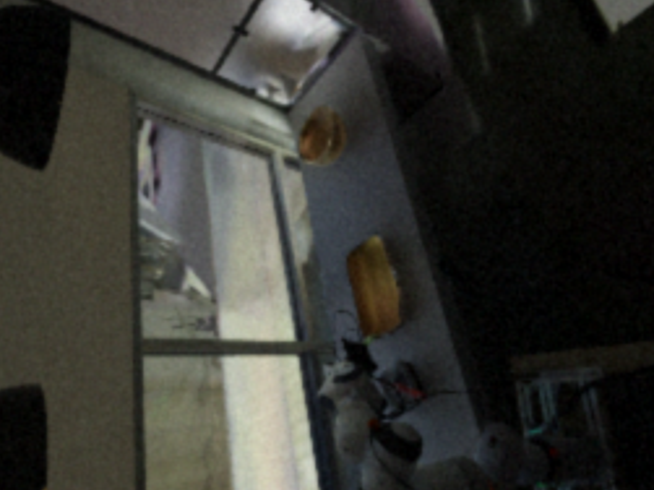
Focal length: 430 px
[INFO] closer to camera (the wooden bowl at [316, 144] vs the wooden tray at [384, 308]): The wooden tray
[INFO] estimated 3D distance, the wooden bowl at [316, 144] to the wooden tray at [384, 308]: 3.4ft
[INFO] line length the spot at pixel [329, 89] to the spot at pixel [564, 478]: 6.9ft
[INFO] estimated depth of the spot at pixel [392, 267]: 5.9ft
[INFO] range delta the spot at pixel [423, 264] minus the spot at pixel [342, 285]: -1.2ft
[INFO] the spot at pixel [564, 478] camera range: 3.8ft
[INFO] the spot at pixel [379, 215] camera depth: 6.5ft
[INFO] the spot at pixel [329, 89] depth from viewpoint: 8.1ft
